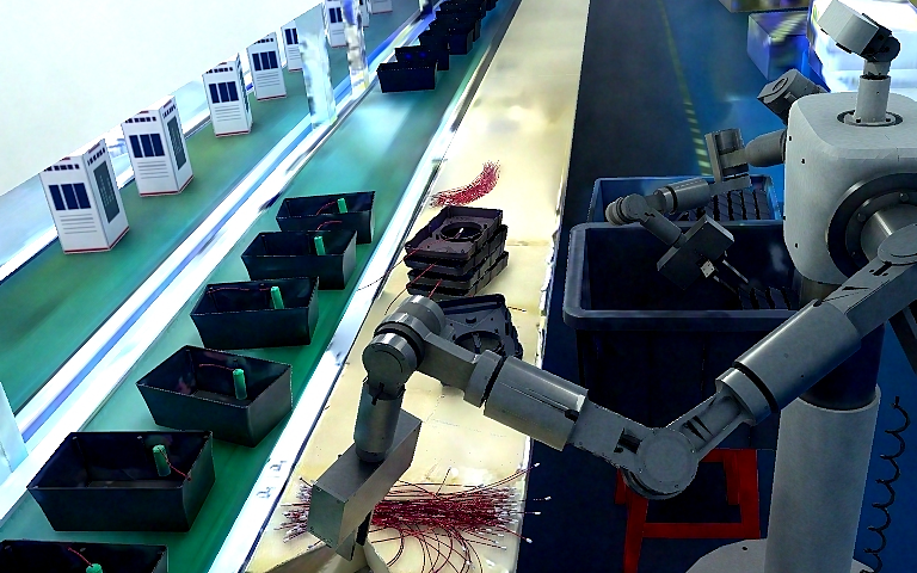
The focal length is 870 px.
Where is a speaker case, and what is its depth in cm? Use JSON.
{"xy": [154, 464], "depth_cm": 154.7}
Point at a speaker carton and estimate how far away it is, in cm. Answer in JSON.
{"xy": [173, 173], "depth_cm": 288.9}
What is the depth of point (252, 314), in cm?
190.0
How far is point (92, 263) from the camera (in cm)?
246.2
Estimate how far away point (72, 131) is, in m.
1.45
